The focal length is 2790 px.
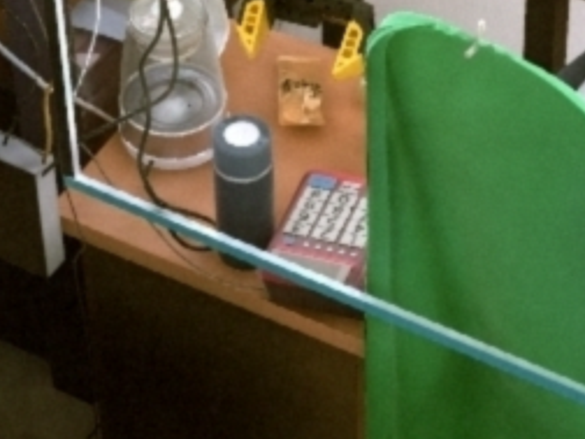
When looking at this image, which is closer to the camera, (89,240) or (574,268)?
(574,268)

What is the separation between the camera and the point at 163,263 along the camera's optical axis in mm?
3133

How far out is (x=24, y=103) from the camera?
308.1 cm

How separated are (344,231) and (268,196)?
10.4 centimetres

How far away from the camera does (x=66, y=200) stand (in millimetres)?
3192

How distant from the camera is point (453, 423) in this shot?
10.420ft

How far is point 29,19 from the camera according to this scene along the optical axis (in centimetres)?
307.9

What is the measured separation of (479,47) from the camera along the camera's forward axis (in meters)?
2.643

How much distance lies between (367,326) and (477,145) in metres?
0.303

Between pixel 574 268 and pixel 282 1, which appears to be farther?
pixel 282 1

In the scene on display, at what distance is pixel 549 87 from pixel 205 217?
2.138 ft

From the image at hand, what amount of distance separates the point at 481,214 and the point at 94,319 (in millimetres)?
632

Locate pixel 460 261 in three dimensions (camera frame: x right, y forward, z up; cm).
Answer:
(17.9, 296.7, -4.5)

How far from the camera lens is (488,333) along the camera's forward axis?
303.3 centimetres

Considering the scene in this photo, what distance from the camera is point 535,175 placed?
273.0 cm

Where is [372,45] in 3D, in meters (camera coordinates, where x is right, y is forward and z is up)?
(0.076, 2.657, 0.166)

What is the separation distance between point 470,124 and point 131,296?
630mm

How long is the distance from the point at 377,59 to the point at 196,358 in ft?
2.176

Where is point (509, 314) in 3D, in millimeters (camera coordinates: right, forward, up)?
(229, 2943, -101)

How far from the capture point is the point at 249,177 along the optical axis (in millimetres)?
3000
